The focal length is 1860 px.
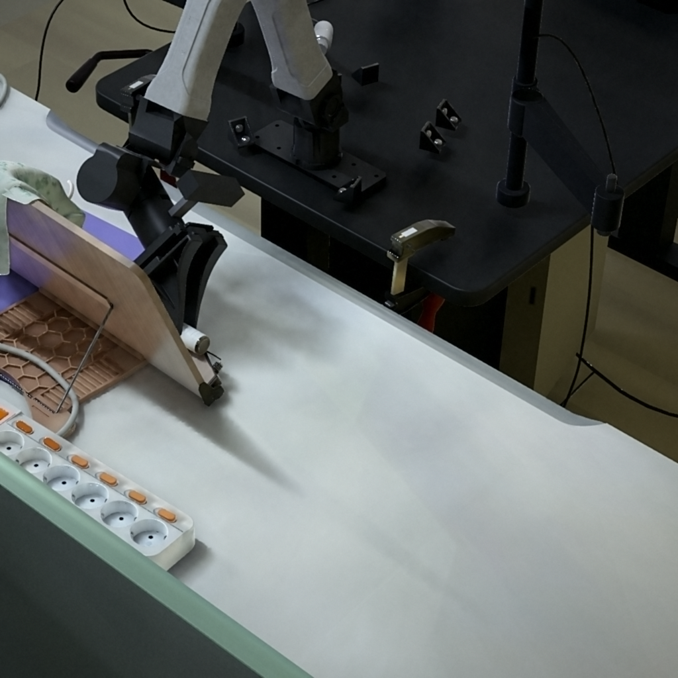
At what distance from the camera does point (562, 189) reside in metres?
2.505

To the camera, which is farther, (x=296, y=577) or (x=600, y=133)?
(x=600, y=133)

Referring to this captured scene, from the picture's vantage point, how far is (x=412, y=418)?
2.157 m

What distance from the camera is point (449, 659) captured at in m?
1.876

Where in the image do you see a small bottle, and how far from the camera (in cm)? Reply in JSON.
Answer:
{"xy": [197, 340], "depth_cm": 215.9}

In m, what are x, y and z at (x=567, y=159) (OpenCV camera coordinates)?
(0.272, -0.214, 2.222)

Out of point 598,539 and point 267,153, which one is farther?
point 267,153

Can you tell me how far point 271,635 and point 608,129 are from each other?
1042mm

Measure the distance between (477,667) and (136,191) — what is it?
695 millimetres

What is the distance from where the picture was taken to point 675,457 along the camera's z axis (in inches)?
125.38

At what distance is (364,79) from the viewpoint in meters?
2.651

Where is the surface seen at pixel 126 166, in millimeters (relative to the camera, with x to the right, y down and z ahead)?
(-246, -199, 2153)

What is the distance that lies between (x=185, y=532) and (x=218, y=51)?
0.597m

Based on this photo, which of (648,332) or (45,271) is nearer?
(45,271)

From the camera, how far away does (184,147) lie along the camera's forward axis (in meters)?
2.194

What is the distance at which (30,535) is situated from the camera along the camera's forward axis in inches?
58.52

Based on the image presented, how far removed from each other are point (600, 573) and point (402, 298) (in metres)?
0.554

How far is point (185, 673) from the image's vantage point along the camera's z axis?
4.640ft
